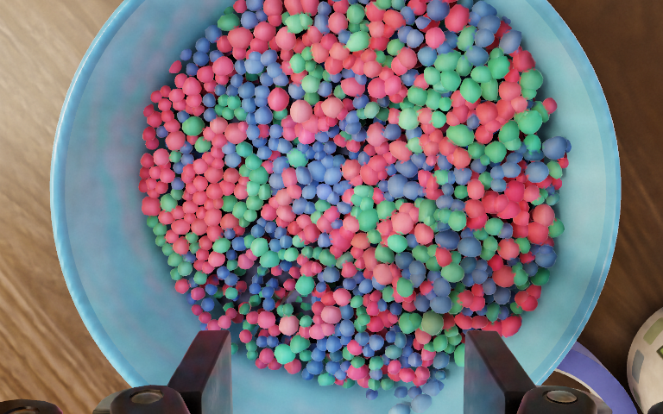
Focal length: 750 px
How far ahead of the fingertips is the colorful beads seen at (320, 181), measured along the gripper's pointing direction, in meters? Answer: about 0.099 meters
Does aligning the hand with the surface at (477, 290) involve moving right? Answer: yes
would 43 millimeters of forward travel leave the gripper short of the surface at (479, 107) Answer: yes
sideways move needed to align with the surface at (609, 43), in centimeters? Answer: 10.3 centimeters to the right
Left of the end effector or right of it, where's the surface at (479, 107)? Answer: right
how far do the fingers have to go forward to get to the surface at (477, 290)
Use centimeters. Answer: about 8.1 centimeters
